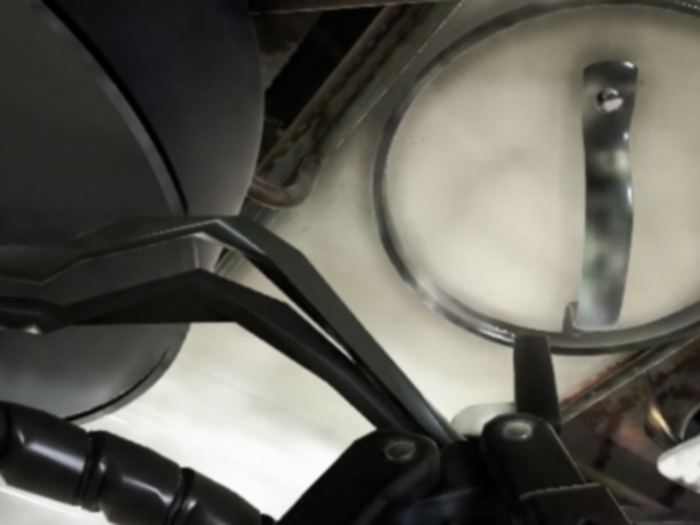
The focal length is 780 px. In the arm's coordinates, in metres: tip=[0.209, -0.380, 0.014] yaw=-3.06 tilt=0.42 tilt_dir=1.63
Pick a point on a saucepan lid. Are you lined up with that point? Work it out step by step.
Saucepan lid: pixel (656, 219)
Where the gripper would land: (586, 103)
Gap right in the image ≈ 0.029 m
Gap up in the image ≈ -0.048 m
Image right, in the arm's axes = (cos(yaw), sin(yaw)) = (cos(-3.06), sin(-3.06)) = (-0.997, -0.082)
Image up, in the arm's axes = (-sin(yaw), cos(yaw)) = (0.082, -0.997)
Move = gap right × image right + gap up × image up = 0.029 × (-0.997, -0.082) + (-0.048) × (0.082, -0.997) = (-0.033, 0.045) m
New position = tip + move = (0.209, -0.380) + (-0.033, 0.045) = (0.176, -0.335) m
Length of the move = √((-0.033)² + 0.045²) = 0.056 m
Lined up (within 0.02 m)? 0.056 ≥ 0.02, so no
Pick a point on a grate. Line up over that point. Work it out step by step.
Grate: pixel (638, 374)
Where the gripper would land: (586, 103)
Gap right in the image ≈ 0.038 m
Gap up in the image ≈ -0.149 m
Image right, in the arm's axes = (cos(yaw), sin(yaw)) = (cos(-3.06), sin(-3.06)) = (-0.997, -0.082)
Image up, in the arm's axes = (-sin(yaw), cos(yaw)) = (0.082, -0.997)
Move = gap right × image right + gap up × image up = 0.038 × (-0.997, -0.082) + (-0.149) × (0.082, -0.997) = (-0.050, 0.145) m
New position = tip + move = (0.209, -0.380) + (-0.050, 0.145) = (0.159, -0.235) m
Length of the move = √((-0.050)² + 0.145²) = 0.153 m
Lined up before the move (within 0.02 m)? 0.153 ≥ 0.02, so no
